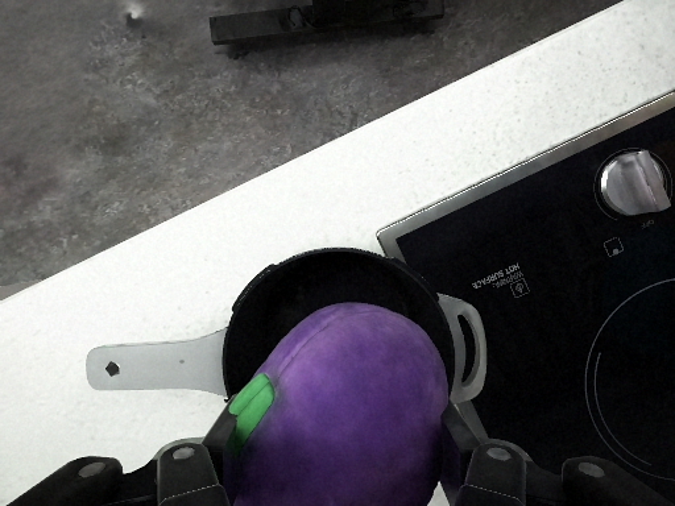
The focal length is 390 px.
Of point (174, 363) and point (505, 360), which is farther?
point (505, 360)

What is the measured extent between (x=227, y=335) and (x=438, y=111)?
0.646 feet

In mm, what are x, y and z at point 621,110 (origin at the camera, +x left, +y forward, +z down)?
(-192, 264, -97)

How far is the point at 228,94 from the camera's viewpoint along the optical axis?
112.7 cm

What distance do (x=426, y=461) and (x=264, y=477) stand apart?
0.045 meters

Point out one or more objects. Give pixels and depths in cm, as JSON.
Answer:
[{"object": "stove knob", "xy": [624, 191], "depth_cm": 25.5}]

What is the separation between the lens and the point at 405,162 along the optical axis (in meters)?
0.265

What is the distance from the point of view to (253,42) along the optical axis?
1.121 meters

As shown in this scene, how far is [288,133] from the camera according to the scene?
1.132 meters

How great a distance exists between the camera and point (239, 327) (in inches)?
8.09

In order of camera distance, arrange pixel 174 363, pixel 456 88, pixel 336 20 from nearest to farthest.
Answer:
pixel 174 363
pixel 456 88
pixel 336 20

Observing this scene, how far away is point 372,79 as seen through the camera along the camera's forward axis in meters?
1.126

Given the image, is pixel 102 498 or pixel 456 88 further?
pixel 456 88

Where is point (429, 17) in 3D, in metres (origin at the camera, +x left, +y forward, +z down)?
(-0.245, 1.045, -0.630)

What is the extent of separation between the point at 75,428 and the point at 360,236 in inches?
9.45

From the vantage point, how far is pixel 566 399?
268mm

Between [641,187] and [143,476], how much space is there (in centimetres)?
29.8

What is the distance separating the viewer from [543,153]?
0.261 meters
